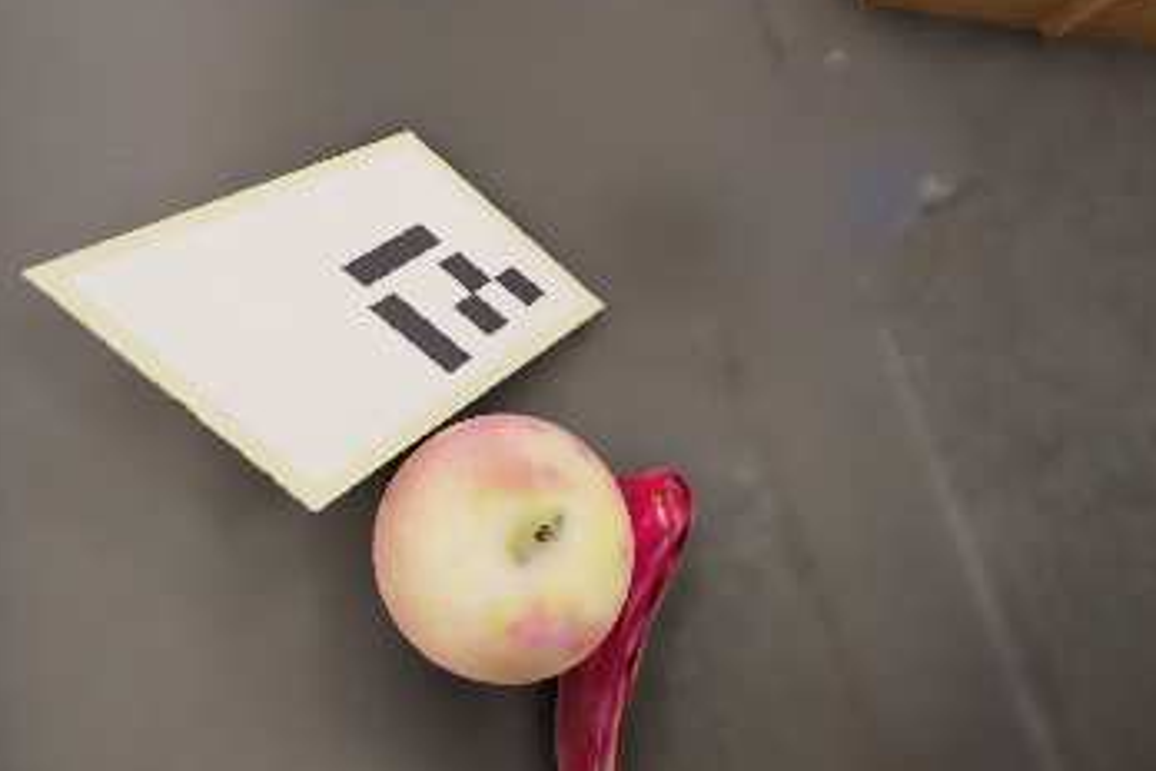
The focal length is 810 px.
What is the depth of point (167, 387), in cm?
22.1
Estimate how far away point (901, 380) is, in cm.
33.7
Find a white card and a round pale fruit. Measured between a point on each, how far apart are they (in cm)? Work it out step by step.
White card: pixel (290, 340), depth ~ 24.5 cm
Round pale fruit: pixel (513, 589), depth ~ 22.8 cm
Difference across the image ~ 9.7 cm
Depth difference = 24.5 - 22.8 = 1.7 cm
Straight-line distance = sqrt(difference across the image**2 + depth difference**2) = sqrt(9.7**2 + 1.7**2) = 9.8 cm
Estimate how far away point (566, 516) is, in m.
0.233
